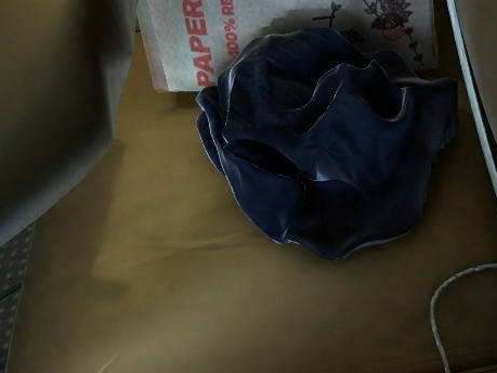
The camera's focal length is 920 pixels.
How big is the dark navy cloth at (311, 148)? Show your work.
Physical span ~ 19.9 cm
Endpoints: (270, 238), (357, 50)
Apparent span = sqrt((357 - 270)**2 + (238 - 50)**2) = 207 px
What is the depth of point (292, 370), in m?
0.778
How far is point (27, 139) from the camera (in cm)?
31.6
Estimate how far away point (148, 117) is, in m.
1.021
